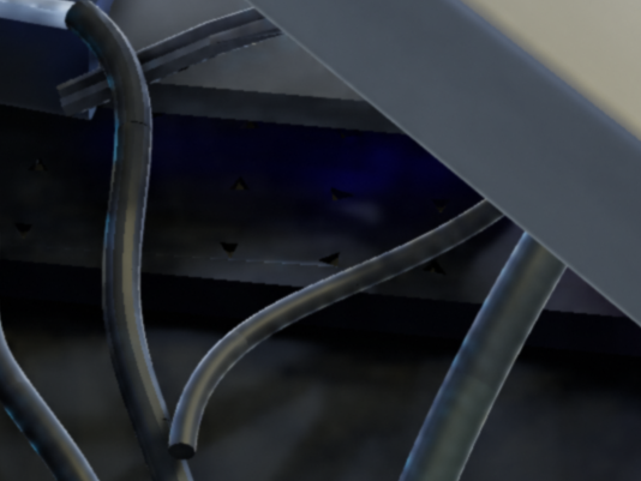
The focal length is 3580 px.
> What distance is point (16,347) from the camera at?
86.5 cm
> I'm trying to figure out if point (99,281) or point (455,76) is closer to the camera. Which?
Point (455,76)
> Tell me if point (42,175) is nearer to the camera than 150 cm.
Yes
